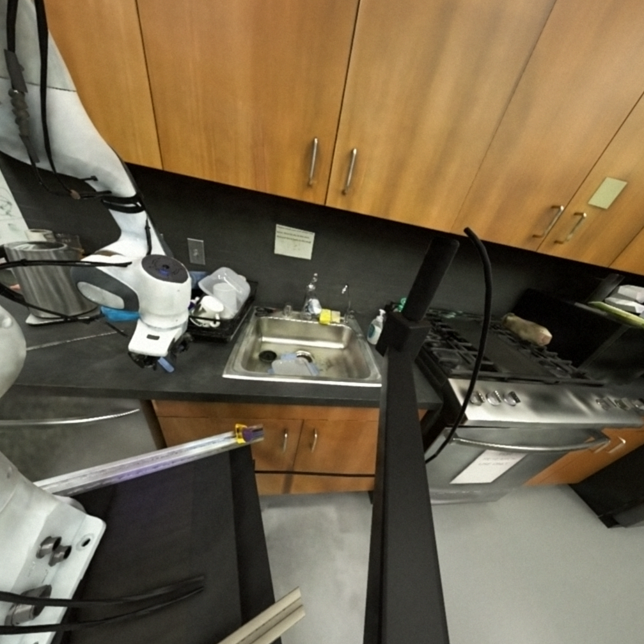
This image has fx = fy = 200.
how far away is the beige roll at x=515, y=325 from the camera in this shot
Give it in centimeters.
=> 108.6 cm
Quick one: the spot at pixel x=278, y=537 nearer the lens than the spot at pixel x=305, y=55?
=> nope
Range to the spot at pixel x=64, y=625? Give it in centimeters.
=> 20.7 cm
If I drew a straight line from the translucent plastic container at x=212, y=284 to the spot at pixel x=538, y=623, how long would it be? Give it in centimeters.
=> 196.0 cm
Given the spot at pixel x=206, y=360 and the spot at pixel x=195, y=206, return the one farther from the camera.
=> the spot at pixel x=195, y=206
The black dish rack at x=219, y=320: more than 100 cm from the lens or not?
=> nope
